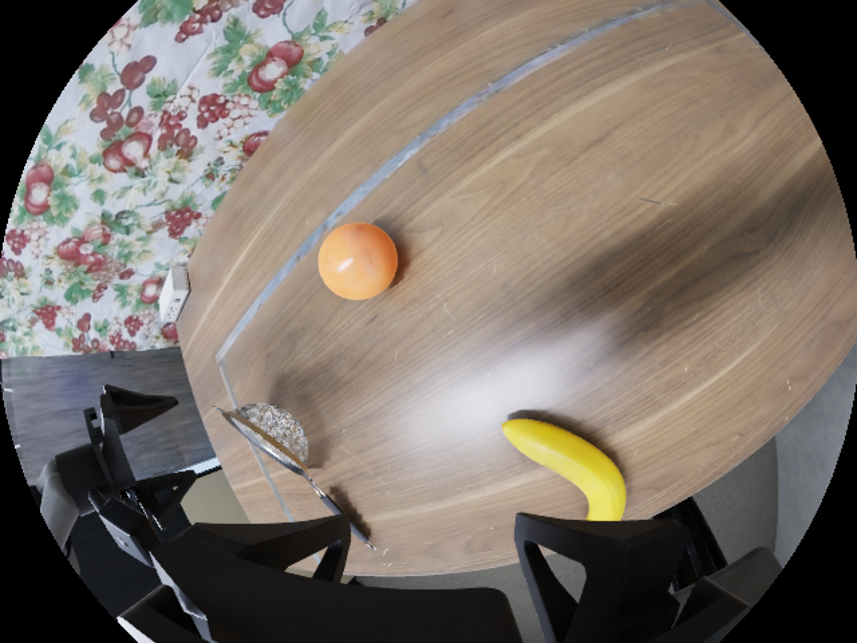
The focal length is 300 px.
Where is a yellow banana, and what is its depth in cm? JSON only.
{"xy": [599, 481], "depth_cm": 19.2}
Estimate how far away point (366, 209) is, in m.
0.314
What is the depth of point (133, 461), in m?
0.901
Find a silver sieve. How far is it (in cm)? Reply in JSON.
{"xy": [297, 454], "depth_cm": 30.9}
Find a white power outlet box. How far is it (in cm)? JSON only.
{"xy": [177, 281], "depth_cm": 49.9}
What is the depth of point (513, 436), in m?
0.231
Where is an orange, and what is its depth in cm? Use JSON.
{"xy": [355, 269], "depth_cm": 24.2}
